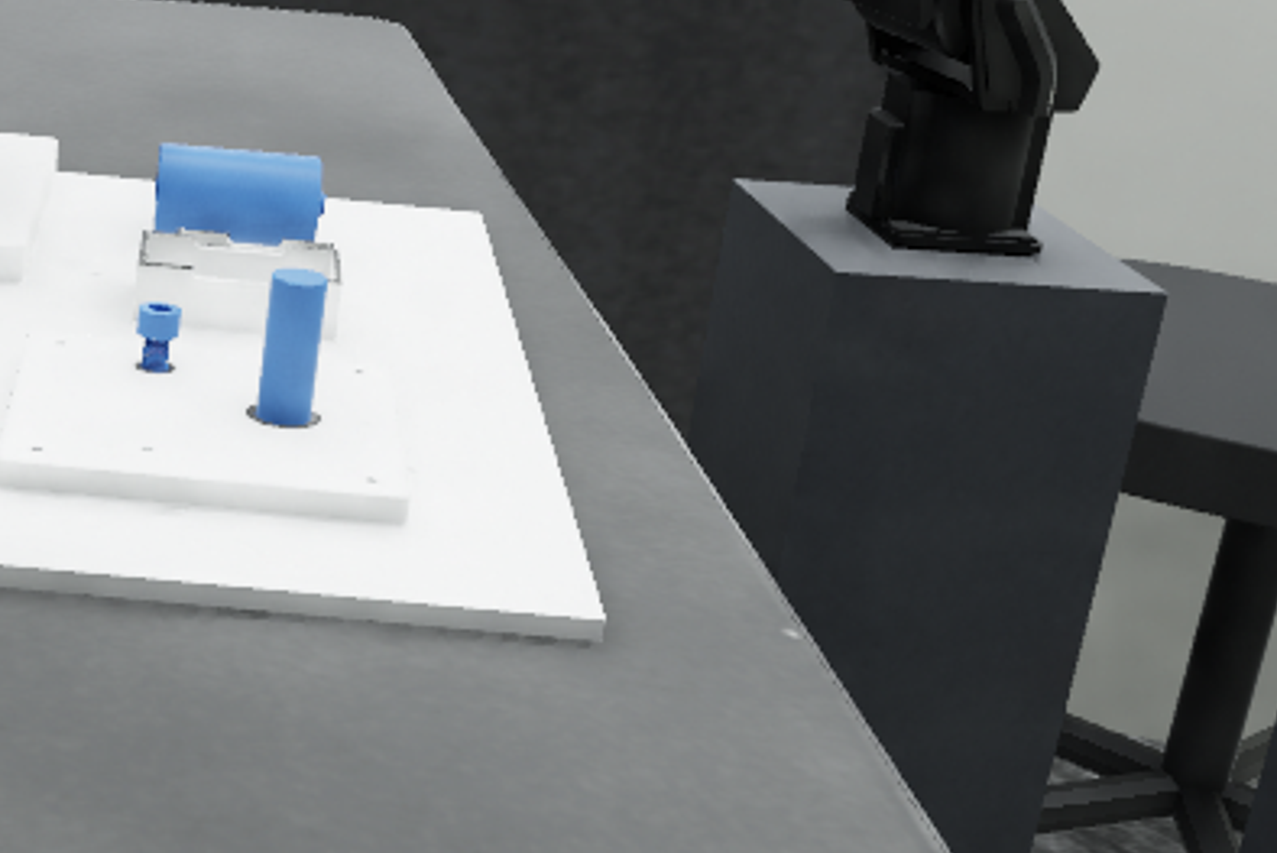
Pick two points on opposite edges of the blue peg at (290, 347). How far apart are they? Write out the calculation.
True span ≈ 4.4 cm
Opposite edges: (282, 424), (300, 269)
Span in pixels = sqrt((300 - 282)^2 + (424 - 269)^2) = 156 px
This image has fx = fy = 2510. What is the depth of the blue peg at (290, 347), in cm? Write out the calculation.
Depth = focal length * true span / span in pixels = 2510 * 4.4 / 156 = 70.8 cm
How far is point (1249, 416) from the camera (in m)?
1.758
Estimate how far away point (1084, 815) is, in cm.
199.8
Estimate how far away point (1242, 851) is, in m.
0.677
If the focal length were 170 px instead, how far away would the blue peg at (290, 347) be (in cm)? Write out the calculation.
Depth = focal length * true span / span in pixels = 170 * 4.4 / 156 = 4.8 cm
